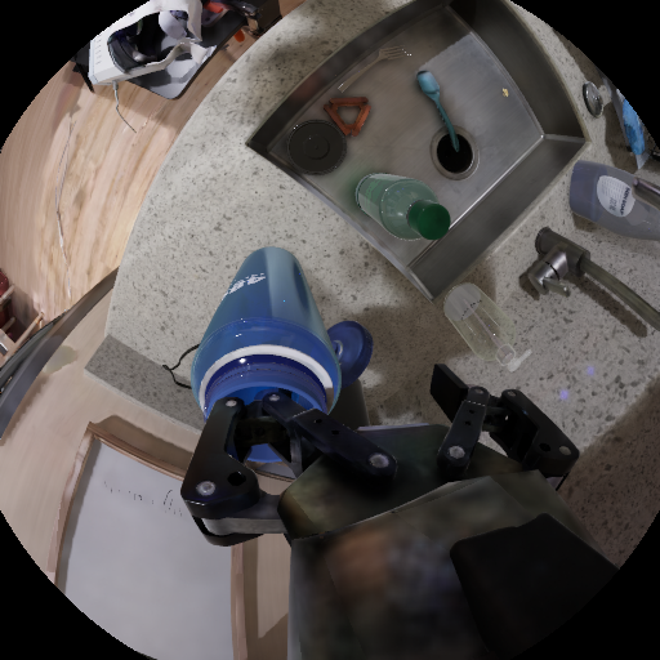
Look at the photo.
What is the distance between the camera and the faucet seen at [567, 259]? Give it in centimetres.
29.3

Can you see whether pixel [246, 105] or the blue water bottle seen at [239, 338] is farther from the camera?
pixel [246, 105]

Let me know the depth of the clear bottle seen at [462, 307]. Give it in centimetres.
37.3

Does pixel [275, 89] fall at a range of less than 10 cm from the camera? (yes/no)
No.

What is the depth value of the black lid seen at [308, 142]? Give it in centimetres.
37.4

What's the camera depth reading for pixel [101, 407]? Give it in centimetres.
31.3

